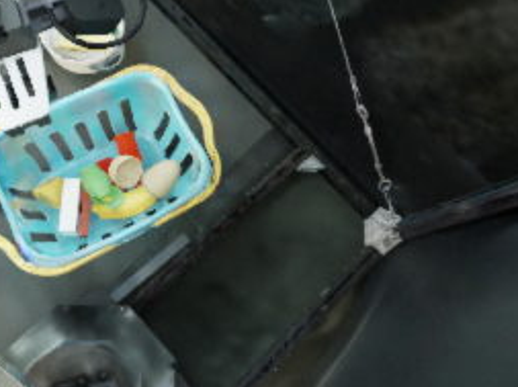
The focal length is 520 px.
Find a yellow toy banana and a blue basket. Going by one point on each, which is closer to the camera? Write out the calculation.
Yellow toy banana: pixel (140, 201), depth ≈ 68.3 cm
Blue basket: pixel (52, 261), depth ≈ 55.6 cm
Comparison: 55.6 < 68.3
Closer: blue basket
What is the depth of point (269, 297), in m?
0.71
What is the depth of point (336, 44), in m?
0.57
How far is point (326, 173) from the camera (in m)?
0.75
